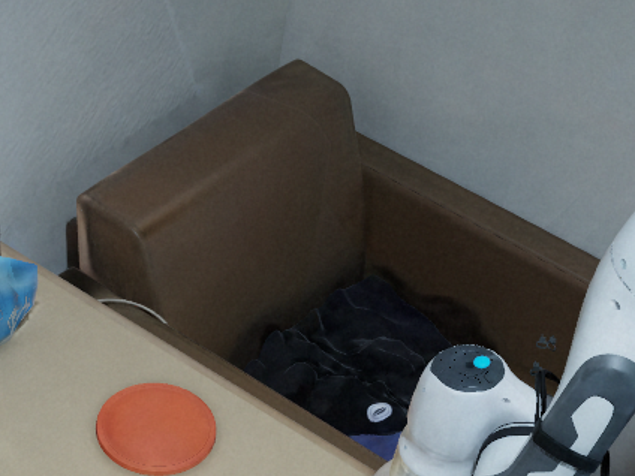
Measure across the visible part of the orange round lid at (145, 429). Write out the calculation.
Real span ≈ 15.6 cm
Edges: (96, 429), (215, 429)
Span in the image = 215 - 96 = 119 px
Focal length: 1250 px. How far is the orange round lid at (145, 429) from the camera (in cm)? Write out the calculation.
Distance from the camera = focal length * real span / span in the image = 1250 * 15.6 / 119 = 163.9 cm
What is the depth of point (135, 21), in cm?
193.2
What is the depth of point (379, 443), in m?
1.94
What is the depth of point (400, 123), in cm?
232.3
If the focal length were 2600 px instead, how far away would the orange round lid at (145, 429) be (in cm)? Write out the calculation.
Distance from the camera = focal length * real span / span in the image = 2600 * 15.6 / 119 = 340.8 cm
